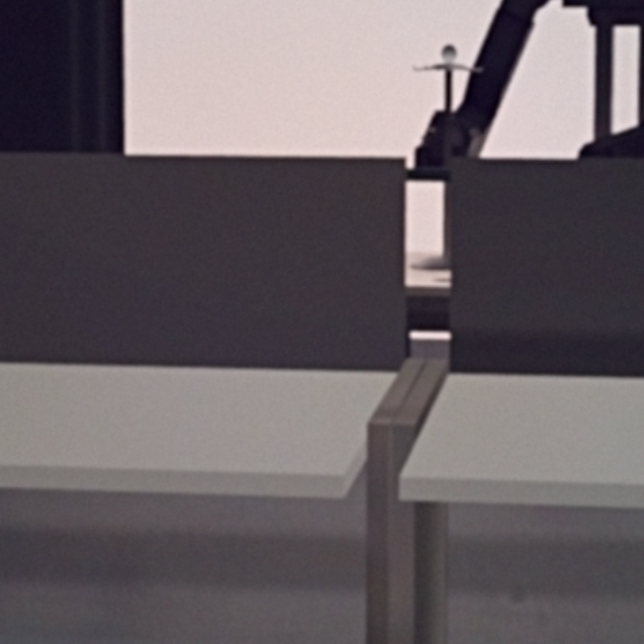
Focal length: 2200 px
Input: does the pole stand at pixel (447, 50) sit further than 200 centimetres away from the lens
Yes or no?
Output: Yes
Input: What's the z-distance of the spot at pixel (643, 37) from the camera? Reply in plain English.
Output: It's 474 centimetres away.
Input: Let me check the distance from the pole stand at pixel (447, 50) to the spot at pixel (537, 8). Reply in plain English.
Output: Estimated: 44 centimetres.
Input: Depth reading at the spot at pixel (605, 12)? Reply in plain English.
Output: Close to 475 centimetres.
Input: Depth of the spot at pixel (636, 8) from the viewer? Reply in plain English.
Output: Estimated at 463 centimetres.
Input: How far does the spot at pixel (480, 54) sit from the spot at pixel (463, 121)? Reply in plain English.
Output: Roughly 15 centimetres in a straight line.
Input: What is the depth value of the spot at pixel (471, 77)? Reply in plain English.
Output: Its depth is about 476 centimetres.
